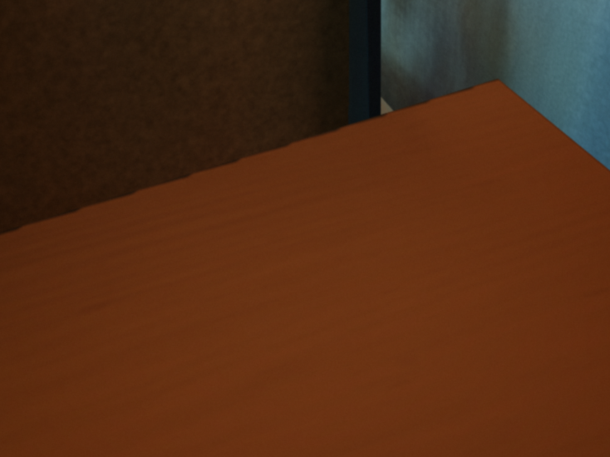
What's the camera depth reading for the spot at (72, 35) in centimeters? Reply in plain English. Roughly 50.4 centimetres.
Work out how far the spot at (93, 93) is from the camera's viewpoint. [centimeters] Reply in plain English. Around 53.3 centimetres.
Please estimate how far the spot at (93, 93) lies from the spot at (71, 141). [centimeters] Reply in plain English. ~3.6 centimetres
